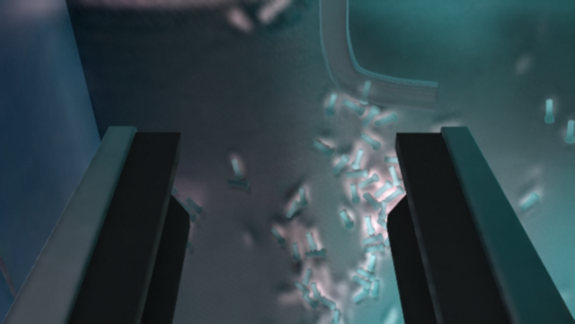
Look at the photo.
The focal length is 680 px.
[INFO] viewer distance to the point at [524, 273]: 83 millimetres.
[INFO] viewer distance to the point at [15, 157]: 161 millimetres.
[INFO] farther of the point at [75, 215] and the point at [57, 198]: The point at [57, 198].
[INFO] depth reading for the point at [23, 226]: 162 millimetres.
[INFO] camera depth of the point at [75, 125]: 215 millimetres.
